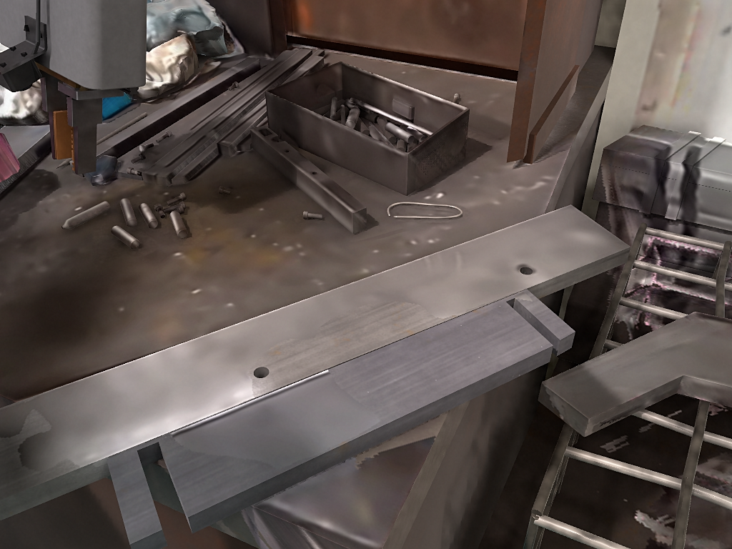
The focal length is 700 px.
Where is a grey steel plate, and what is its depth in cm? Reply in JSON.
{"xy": [251, 442], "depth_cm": 38.7}
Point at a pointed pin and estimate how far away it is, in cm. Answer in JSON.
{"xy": [76, 218], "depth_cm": 57.8}
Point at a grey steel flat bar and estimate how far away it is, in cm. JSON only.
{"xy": [353, 208], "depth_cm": 56.3}
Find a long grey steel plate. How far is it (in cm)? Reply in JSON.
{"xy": [571, 247], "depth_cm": 52.8}
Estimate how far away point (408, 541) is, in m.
0.489
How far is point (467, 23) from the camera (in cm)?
77.8
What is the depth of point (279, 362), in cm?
43.6
